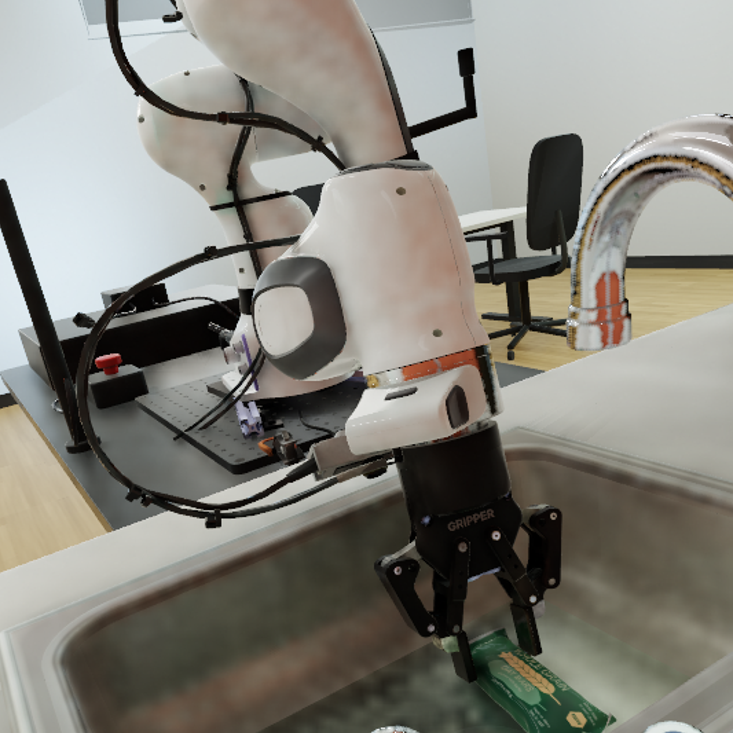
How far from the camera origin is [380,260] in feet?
1.55

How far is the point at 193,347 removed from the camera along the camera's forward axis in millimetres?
1540

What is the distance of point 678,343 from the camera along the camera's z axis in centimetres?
89.1

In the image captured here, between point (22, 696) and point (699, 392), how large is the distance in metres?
0.62

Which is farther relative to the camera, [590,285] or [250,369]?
[250,369]

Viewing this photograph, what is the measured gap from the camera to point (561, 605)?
0.60 meters

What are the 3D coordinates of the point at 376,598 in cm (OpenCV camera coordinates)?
(0.7, 19.5, 59.6)

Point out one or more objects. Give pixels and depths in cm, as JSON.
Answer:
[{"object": "green snack bar", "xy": [534, 684], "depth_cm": 47.2}]

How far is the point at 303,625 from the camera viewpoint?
1.848 ft

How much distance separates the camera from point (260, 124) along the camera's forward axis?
62.2 centimetres

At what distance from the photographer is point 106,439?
40.94 inches

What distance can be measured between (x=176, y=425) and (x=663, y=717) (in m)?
0.80

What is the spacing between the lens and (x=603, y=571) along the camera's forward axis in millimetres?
599

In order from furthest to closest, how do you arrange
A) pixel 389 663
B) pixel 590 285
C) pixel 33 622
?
pixel 389 663 > pixel 33 622 > pixel 590 285

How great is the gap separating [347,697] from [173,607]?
0.15 m

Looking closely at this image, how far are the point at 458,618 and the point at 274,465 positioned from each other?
38.5 centimetres

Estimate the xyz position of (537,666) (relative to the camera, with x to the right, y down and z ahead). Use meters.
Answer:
(0.117, 0.208, 0.490)
